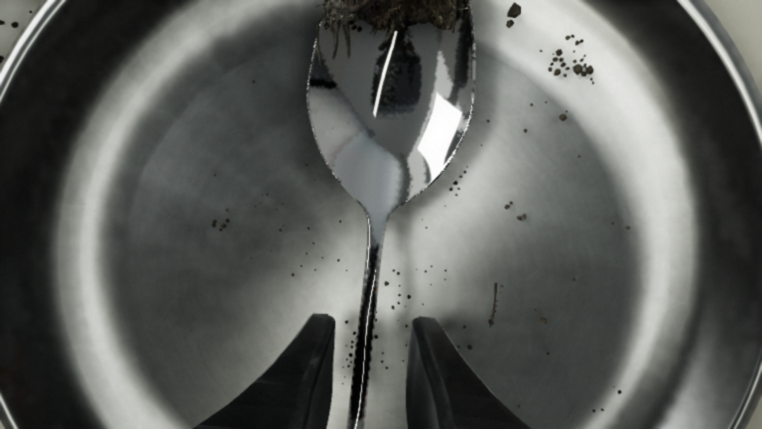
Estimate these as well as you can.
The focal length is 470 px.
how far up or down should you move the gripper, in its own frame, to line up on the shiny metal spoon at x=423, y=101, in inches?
2.4 inches up
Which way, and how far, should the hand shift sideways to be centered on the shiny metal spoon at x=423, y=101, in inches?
0.5 inches to the right
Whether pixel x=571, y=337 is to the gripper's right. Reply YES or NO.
YES
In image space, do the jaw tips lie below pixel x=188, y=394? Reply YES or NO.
NO
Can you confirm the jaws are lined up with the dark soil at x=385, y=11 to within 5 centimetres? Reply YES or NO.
NO
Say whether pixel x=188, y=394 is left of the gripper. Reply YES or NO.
YES
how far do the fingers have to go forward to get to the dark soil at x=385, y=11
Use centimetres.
1.2 centimetres
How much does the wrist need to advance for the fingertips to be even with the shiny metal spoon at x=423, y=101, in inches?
0.6 inches
